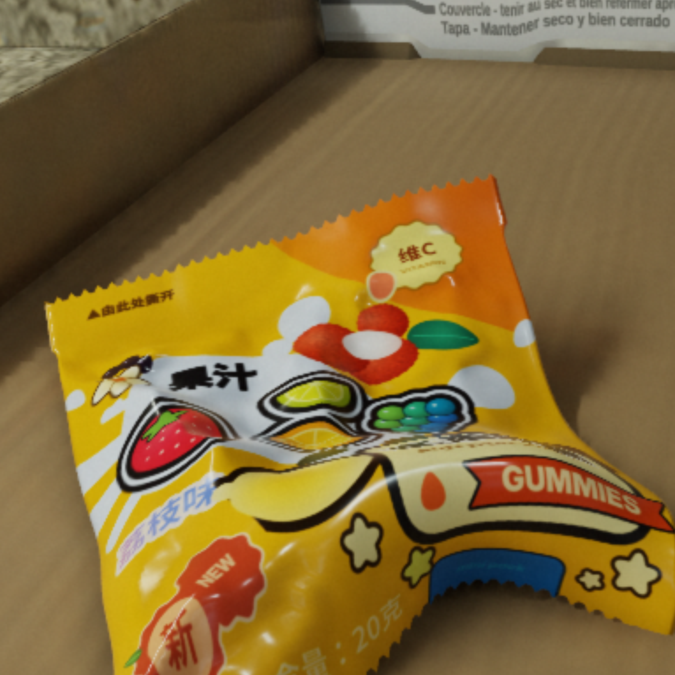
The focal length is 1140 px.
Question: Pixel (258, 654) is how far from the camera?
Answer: 140 mm.

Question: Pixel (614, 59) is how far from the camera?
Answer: 385 mm.

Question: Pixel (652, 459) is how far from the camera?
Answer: 189 mm.

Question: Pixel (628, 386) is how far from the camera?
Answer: 209 mm.

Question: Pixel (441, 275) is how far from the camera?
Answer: 205 mm.

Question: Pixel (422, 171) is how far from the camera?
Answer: 310 mm.

